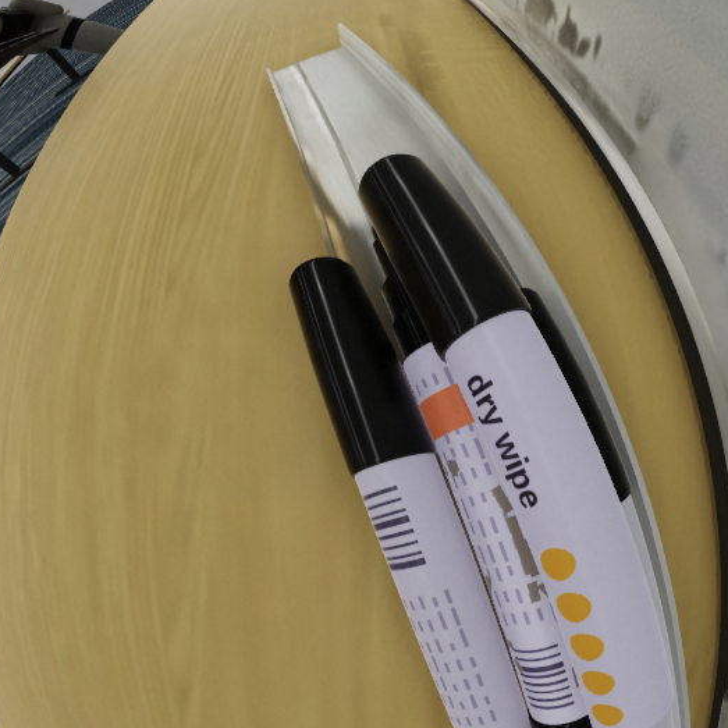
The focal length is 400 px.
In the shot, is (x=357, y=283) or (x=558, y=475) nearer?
(x=558, y=475)

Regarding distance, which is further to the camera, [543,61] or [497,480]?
[543,61]

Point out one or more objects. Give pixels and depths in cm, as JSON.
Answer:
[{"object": "marker", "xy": [408, 508], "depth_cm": 6.3}]

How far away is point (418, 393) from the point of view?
0.256 ft

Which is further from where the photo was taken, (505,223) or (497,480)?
(505,223)

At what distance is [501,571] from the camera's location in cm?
6.1

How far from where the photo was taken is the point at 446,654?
5.5 centimetres

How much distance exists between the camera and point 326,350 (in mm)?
73

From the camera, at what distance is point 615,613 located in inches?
1.63

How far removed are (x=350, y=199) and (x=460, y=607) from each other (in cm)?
10.7

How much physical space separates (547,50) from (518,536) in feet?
0.528

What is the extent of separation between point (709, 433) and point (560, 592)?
62 mm

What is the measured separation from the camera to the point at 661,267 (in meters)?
0.085

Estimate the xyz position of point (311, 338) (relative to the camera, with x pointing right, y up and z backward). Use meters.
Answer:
(-0.010, 0.005, -0.076)

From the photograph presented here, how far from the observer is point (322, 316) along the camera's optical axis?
7.5 cm

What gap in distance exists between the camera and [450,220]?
0.212ft

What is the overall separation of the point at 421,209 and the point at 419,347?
0.027 m

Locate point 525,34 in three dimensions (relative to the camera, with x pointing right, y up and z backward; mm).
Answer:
(65, 138, -116)
